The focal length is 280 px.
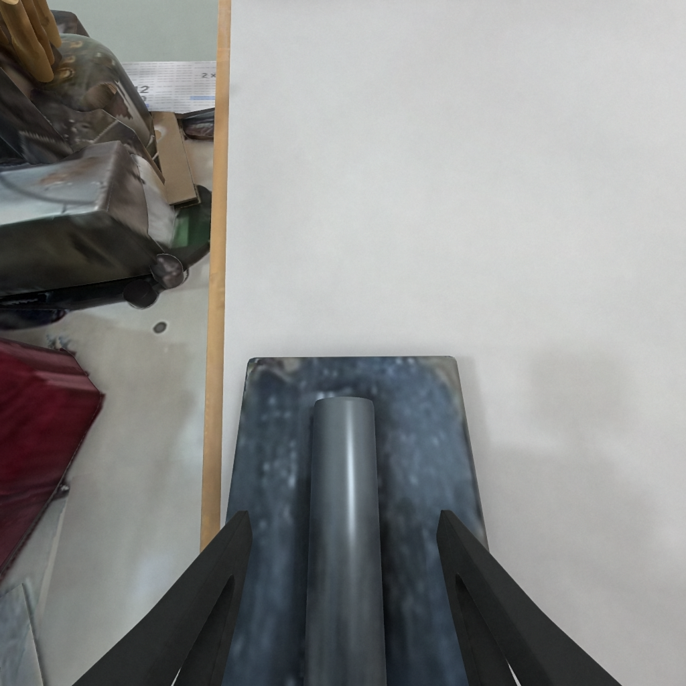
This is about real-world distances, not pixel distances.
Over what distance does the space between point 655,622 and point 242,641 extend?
0.178m

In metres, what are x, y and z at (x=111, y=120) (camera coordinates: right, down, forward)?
(-0.251, -0.242, 0.299)

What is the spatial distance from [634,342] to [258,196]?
29.0cm

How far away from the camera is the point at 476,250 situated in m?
0.207

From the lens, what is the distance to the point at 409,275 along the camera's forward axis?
19.9cm

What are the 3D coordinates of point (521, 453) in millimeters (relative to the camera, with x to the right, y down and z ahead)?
(98, 61, 152)

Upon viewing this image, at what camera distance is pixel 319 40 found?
33.5 centimetres

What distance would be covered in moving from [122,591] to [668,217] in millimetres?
518

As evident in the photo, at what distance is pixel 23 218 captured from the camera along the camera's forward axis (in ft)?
0.749

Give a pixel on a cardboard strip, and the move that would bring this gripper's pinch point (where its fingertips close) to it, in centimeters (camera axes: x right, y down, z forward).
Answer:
[172,171], offset (-22.5, -28.5, 27.5)

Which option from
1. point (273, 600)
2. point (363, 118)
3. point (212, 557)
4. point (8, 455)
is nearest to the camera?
point (212, 557)

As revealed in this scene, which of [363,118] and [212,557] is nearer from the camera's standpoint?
[212,557]

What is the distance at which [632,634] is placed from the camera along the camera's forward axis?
122mm

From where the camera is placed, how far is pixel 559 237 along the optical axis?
0.211 m

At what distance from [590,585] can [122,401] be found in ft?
1.199

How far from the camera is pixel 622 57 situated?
315mm

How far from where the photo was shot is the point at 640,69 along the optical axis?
0.998 feet

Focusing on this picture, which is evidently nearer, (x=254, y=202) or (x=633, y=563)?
(x=633, y=563)
